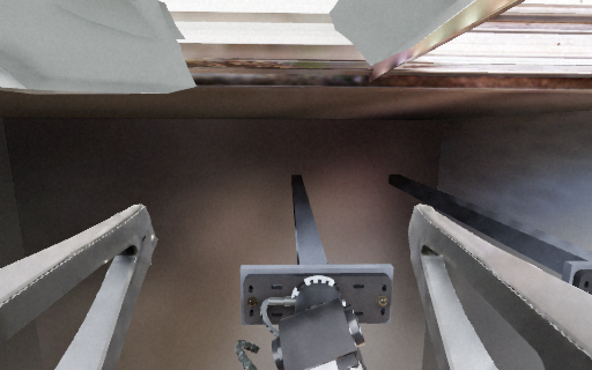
Relative to the camera, point (333, 285) sits at a depth of 40.4 cm.
In the depth comparison of point (343, 331) and point (569, 269), the closer one is point (343, 331).
Along the camera's viewing axis, point (383, 302) is 41.6 cm out.
Measured in 3D, the distance from point (555, 10) to point (383, 302) is 39.0 cm.
Point (424, 219) appears at a camera distance of 9.6 cm.
Point (308, 313) sits 30.7 cm from the camera.
The camera sees point (555, 10) at a depth of 32.8 cm.
